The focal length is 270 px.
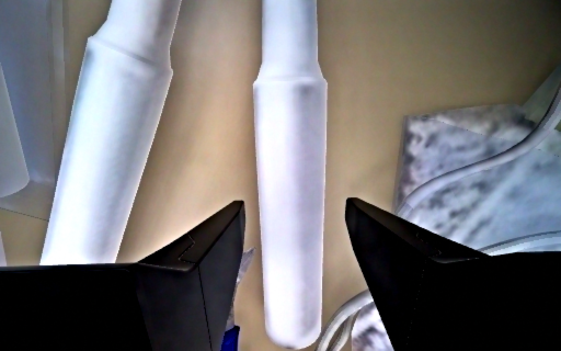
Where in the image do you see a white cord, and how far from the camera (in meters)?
(460, 172), 0.123 meters

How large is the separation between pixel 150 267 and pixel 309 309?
0.337 ft

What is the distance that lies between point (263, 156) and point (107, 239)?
8.1cm

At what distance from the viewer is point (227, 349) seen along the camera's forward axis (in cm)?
14.5

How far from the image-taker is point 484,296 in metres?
0.047

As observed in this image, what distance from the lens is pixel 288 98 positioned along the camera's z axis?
10.2 cm

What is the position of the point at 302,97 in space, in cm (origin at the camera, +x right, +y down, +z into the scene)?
(0.9, -3.0, 10.2)

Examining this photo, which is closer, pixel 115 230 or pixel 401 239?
pixel 401 239

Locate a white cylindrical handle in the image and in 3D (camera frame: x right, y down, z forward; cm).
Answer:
(294, 83), at (0.5, -3.4, 10.1)

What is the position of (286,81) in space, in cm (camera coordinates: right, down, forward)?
(0.2, -3.5, 10.1)

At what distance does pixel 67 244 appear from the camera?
11.4 cm

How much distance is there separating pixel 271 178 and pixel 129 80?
2.55 inches

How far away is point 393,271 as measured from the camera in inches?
2.97

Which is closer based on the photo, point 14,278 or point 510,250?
point 14,278

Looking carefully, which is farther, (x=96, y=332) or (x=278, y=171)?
(x=278, y=171)

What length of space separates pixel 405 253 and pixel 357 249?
3.1 centimetres

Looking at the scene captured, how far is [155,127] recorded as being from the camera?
0.119 metres

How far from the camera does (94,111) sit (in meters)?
0.101

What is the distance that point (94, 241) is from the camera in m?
0.118
